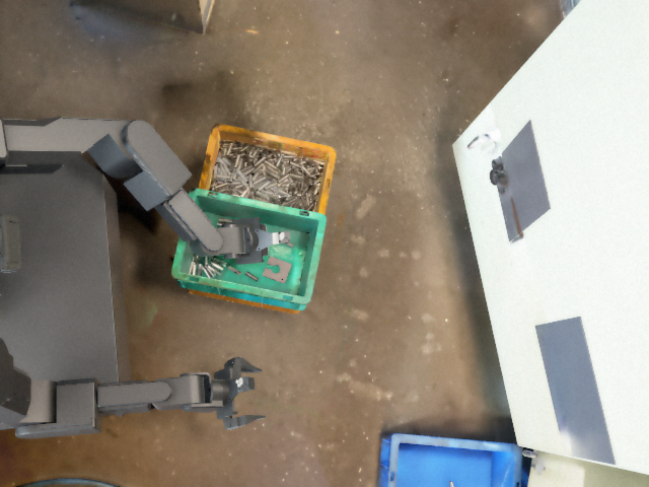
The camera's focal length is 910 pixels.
pixel (x=162, y=226) camera depth: 2.32 m
pixel (x=414, y=206) depth from viewpoint: 2.38 m
the yellow plastic crate @ (x=326, y=154) camera range: 2.22 m
sensor-to-slotted metal plate @ (x=286, y=267) distance: 2.14 m
spatial distance the blue-gray hose @ (x=45, y=482) to the slotted metal plate @ (x=286, y=267): 0.78 m
the yellow plastic crate @ (x=326, y=154) → pixel (x=182, y=49) length: 0.51 m
farther target (pixel (x=588, y=106), the blue-gray hose @ (x=45, y=482)): the blue-gray hose @ (x=45, y=482)
